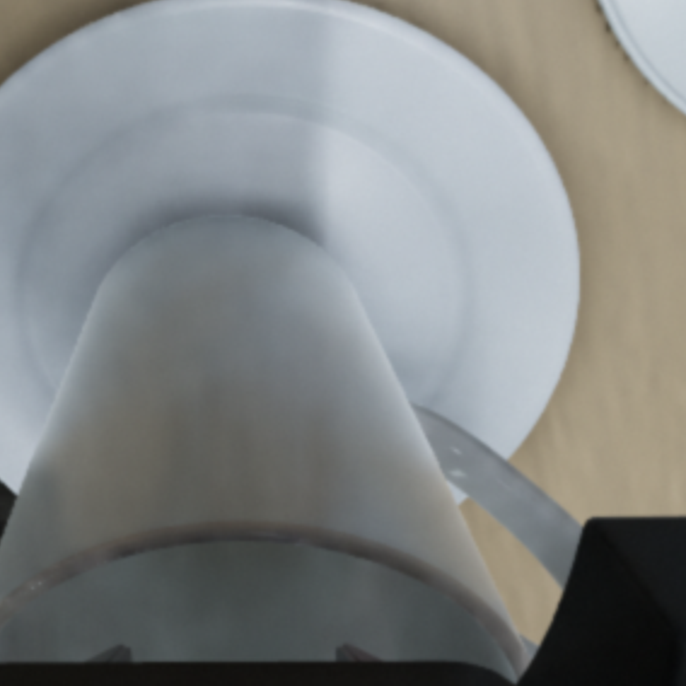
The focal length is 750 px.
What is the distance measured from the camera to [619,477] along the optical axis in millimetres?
283

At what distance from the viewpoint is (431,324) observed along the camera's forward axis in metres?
0.236

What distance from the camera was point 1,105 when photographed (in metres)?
0.170

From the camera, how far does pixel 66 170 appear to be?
0.622ft

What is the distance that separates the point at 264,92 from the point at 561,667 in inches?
6.14

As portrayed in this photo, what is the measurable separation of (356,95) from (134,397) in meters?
0.103

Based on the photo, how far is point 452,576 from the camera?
111 mm

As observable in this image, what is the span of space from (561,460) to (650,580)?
0.232m

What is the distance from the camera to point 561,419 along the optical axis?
26.7 cm

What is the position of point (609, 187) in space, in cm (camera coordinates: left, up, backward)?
(-7.3, 4.6, -22.5)

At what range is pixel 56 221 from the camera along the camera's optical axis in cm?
19.9

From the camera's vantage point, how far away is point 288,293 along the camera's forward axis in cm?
16.3

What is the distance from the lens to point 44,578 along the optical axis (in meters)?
0.100

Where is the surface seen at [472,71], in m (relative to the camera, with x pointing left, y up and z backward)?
(-0.031, 0.068, -0.186)

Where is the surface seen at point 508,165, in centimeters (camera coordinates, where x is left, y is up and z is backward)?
(-4.2, 4.8, -20.3)
